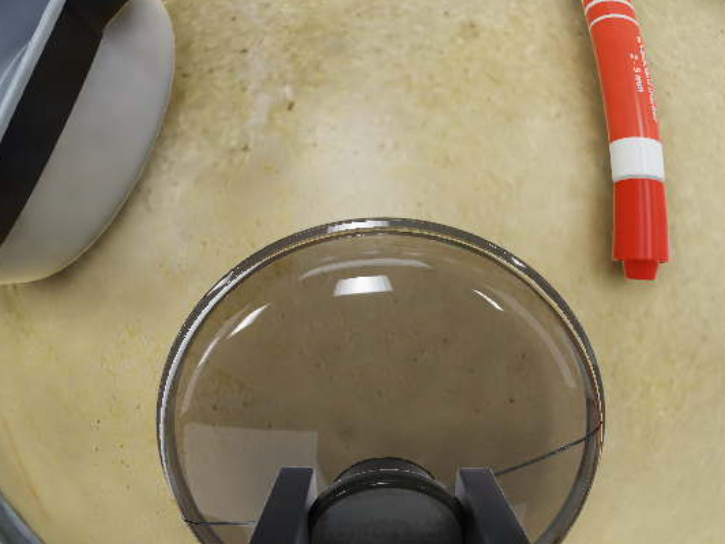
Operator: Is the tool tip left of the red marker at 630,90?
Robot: Yes
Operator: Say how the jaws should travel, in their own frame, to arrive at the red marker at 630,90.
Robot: 2.8 inches right, 4.1 inches up, 0.6 inches forward
